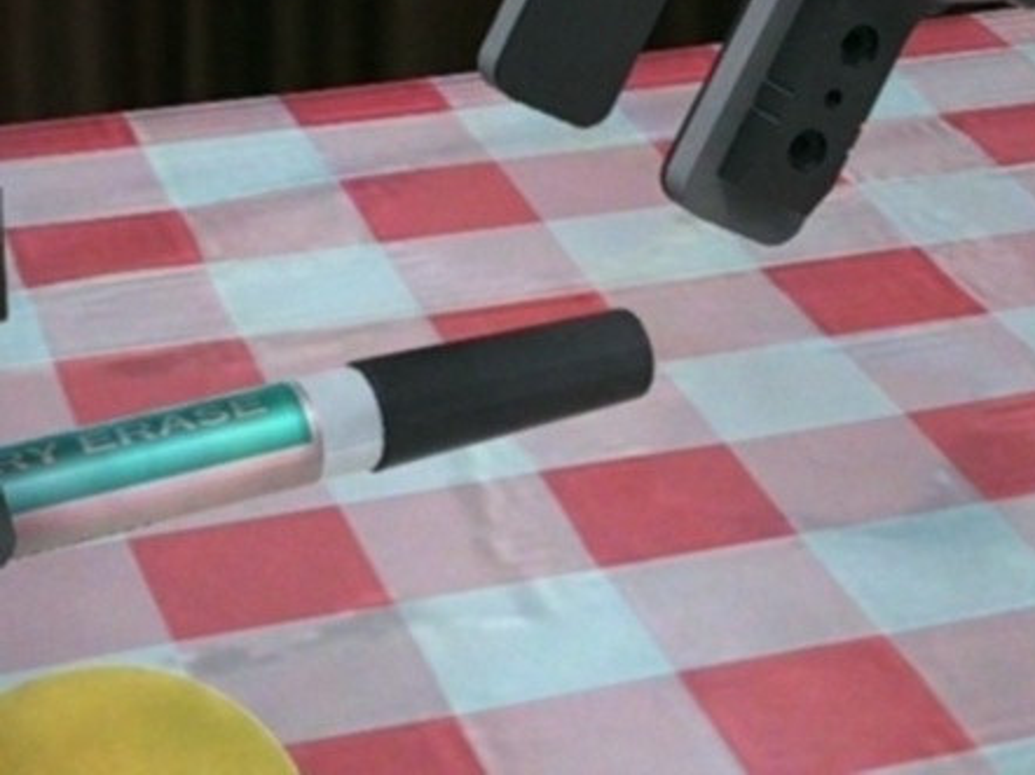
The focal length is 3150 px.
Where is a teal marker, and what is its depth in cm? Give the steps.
Pixel: (134, 450)
Edge pixels: (174, 405), (201, 512)
Size in the image = √((201 - 174)² + (512 - 405)²) = 110 px
Physical size ≈ 1.5 cm
Depth = focal length × physical size / size in the image = 3150 × 1.5 / 110 = 43.0 cm
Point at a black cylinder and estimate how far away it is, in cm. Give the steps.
Pixel: (417, 385)
Edge pixels: (492, 332), (517, 432)
Size in the image = √((517 - 492)² + (432 - 332)²) = 103 px
Physical size ≈ 1.5 cm
Depth = focal length × physical size / size in the image = 3150 × 1.5 / 103 = 45.9 cm
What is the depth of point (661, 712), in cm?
54.9
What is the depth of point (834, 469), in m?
0.638
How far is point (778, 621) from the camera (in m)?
0.580
